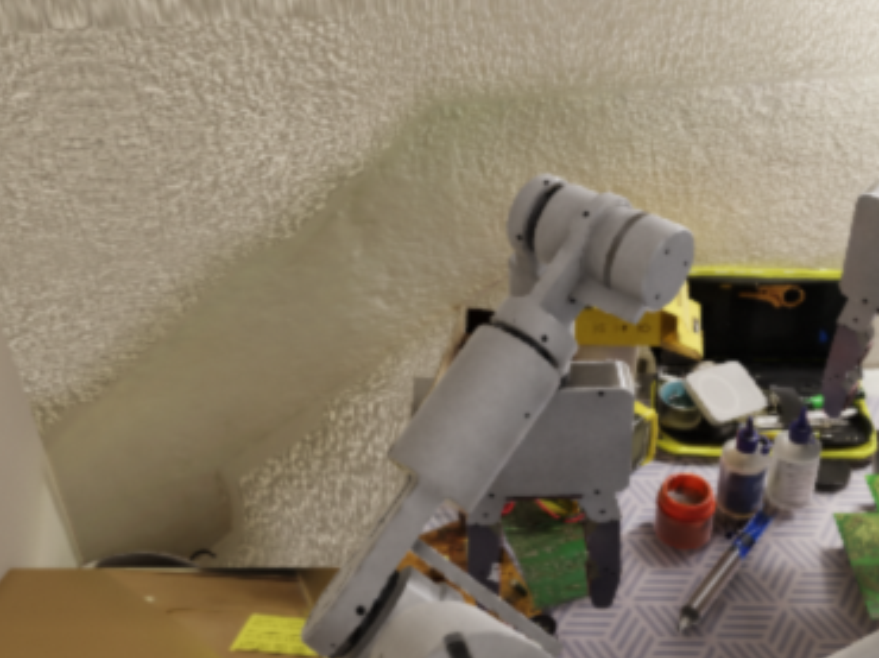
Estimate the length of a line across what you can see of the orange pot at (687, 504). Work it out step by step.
Real span: about 8.5 cm
Opposite edges: (680, 548), (688, 473)
Apparent span = sqrt((688 - 680)^2 + (548 - 473)^2) = 75 px
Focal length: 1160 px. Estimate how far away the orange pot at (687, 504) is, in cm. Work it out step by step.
Depth = focal length * real span / apparent span = 1160 * 8.5 / 75 = 131.5 cm
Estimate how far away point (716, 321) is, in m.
1.51
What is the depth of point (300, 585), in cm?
150.4
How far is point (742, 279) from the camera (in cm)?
144.6
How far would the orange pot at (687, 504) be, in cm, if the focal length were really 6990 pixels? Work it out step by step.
Depth = focal length * real span / apparent span = 6990 * 8.5 / 75 = 792.2 cm
